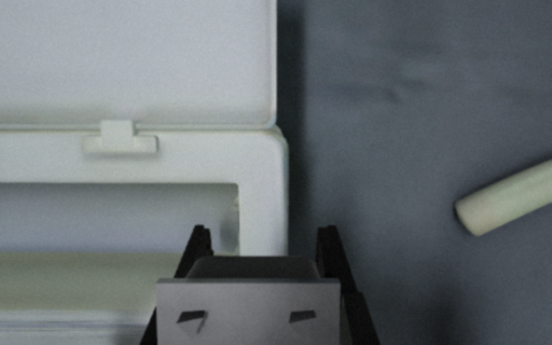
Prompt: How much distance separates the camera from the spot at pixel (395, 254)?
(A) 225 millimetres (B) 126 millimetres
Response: A

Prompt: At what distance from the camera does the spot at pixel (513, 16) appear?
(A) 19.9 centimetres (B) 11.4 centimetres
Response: A

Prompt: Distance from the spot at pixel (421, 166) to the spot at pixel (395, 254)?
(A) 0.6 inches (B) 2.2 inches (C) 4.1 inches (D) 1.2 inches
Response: B

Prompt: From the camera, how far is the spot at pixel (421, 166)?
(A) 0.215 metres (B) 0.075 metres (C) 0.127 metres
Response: A

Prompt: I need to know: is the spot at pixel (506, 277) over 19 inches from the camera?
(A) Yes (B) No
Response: B

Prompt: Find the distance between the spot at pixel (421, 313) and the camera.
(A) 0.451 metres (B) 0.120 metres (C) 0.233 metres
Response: C

